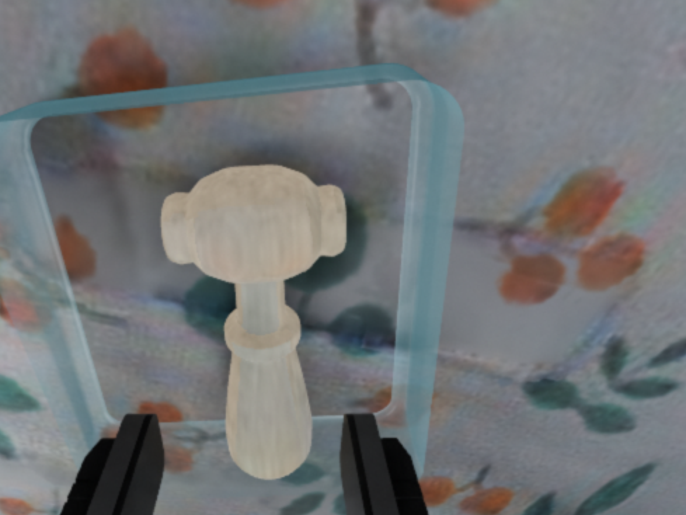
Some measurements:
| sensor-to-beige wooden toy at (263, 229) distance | 0.104 m |
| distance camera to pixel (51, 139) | 0.116 m |
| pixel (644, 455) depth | 0.221 m |
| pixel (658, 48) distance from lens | 0.126 m |
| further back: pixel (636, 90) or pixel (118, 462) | Pixel (636, 90) |
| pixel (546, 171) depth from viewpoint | 0.141 m |
